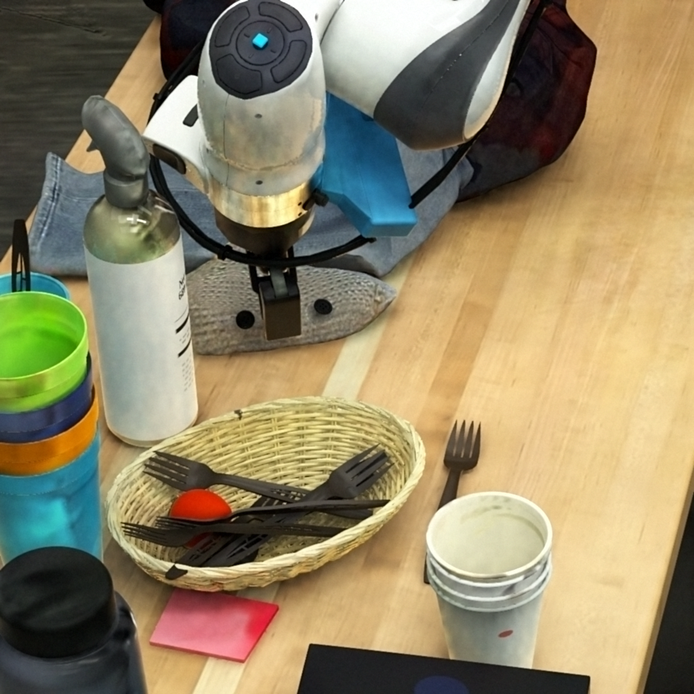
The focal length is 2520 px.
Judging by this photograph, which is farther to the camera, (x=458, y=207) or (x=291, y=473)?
(x=458, y=207)

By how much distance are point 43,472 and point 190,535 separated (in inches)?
5.52

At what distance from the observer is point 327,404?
6.011 feet

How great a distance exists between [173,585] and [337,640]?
0.400ft

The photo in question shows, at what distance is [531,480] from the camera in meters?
1.838

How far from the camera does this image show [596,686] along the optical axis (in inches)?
65.91

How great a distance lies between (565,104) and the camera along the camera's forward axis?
208.4cm

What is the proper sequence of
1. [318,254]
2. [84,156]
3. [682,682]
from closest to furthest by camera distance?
1. [318,254]
2. [84,156]
3. [682,682]

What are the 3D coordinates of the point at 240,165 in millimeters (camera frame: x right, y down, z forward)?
(-73, -123, 1715)

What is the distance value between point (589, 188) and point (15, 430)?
0.682 meters

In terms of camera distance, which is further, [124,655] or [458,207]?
[458,207]

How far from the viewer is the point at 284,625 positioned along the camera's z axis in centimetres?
173.3

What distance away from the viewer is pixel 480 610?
160.9 cm

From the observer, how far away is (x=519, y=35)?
6.729 feet

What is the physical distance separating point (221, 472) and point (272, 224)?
7.33 inches

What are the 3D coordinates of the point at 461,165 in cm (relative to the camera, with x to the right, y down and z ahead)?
(9.4, -14.8, 206.4)

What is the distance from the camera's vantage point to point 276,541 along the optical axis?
5.863 ft

